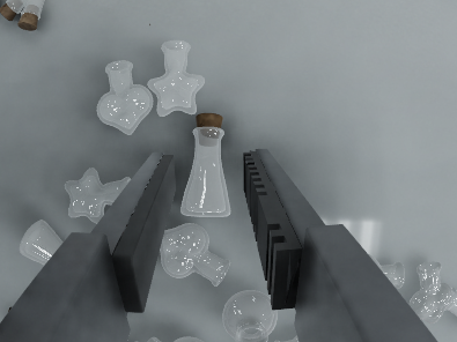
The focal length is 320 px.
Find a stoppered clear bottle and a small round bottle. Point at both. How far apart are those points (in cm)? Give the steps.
Stoppered clear bottle: pixel (207, 155), depth: about 9.9 cm
Small round bottle: pixel (259, 320), depth: about 8.8 cm
Difference across the image: about 5.3 cm
Depth difference = 9.9 - 8.8 = 1.1 cm
Distance = sqrt(difference across the image^2 + depth difference^2) = sqrt(5.3^2 + 1.1^2) = 5.4 cm
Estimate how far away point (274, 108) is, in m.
0.109
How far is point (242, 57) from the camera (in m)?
0.110
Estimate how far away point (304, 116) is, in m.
0.109
